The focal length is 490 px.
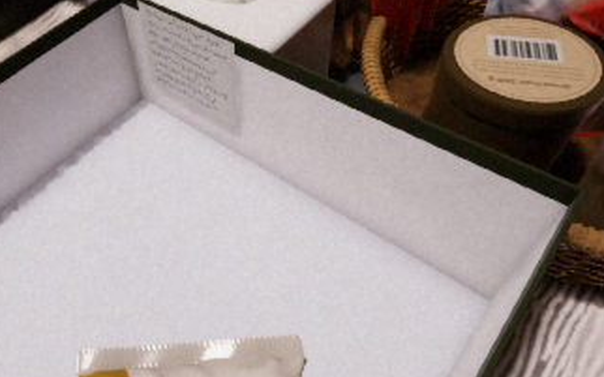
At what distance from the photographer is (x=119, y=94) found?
1.376ft

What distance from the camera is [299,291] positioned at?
0.347 metres

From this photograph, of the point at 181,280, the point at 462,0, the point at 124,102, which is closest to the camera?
the point at 181,280

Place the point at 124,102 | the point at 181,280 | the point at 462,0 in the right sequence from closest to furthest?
the point at 181,280, the point at 124,102, the point at 462,0

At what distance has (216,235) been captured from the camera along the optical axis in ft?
1.209

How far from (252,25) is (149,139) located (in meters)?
0.137

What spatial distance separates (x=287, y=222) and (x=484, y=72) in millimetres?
162

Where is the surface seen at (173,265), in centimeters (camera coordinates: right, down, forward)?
(-9.5, 5.6, 35.1)

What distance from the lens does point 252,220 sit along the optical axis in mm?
379

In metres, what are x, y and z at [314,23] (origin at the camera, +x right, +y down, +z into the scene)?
(0.006, -0.129, 0.390)

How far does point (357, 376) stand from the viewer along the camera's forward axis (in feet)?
1.044

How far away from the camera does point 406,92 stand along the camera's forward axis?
0.461 metres

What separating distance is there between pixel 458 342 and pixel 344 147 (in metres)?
0.139

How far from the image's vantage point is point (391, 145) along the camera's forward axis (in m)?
0.310

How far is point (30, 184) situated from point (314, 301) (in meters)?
0.248

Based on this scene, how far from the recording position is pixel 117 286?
33.8 centimetres

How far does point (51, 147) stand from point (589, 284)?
1.318 feet

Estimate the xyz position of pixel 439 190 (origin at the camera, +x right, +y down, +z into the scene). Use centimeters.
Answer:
(7.6, 0.0, 31.3)

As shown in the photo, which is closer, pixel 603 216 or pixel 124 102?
pixel 603 216

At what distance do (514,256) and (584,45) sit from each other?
0.456ft

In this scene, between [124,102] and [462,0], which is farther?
[462,0]

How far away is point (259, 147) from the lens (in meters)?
0.391
